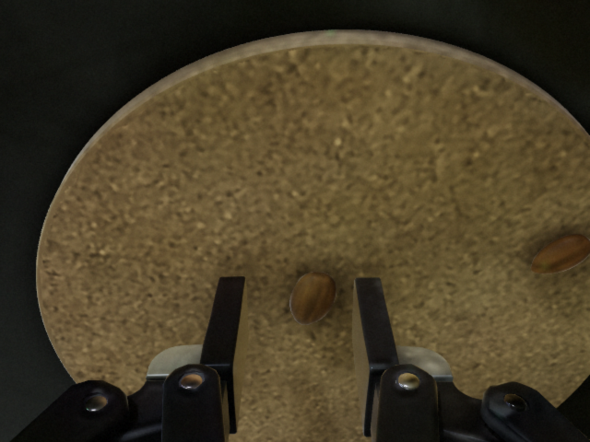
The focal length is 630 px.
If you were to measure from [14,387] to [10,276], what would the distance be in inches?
2.14

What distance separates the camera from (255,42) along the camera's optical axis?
0.497 feet

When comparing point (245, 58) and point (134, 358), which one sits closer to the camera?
point (245, 58)

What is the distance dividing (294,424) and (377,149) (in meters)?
0.115

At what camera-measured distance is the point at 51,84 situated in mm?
161

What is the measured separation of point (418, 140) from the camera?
0.160 m

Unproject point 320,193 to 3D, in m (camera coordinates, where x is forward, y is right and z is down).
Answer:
(0.170, 0.007, -0.007)

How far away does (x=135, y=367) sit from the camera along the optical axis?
21.1 centimetres

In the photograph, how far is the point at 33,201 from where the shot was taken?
18.2 cm

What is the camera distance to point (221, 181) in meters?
0.167

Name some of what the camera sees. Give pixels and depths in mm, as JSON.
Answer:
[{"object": "nut", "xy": [304, 306], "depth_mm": 184}]

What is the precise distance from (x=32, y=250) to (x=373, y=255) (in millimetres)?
103

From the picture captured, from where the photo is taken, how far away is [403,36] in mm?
150

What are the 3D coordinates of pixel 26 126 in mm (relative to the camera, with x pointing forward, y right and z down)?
(168, -71, -25)

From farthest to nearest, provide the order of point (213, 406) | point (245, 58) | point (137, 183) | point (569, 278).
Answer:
1. point (569, 278)
2. point (137, 183)
3. point (245, 58)
4. point (213, 406)

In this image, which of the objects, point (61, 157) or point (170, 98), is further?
point (61, 157)

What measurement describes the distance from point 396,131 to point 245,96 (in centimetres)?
3.9

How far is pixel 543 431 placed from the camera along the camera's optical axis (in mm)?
117
